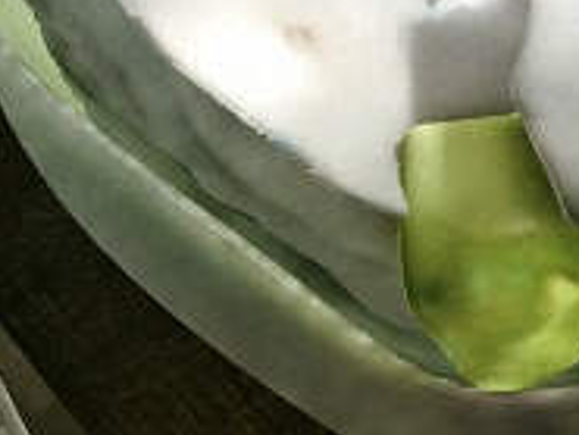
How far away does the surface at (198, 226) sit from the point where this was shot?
about 80.5 cm
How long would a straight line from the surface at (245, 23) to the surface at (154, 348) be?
about 31.2 cm
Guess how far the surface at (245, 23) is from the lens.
about 75.2 cm
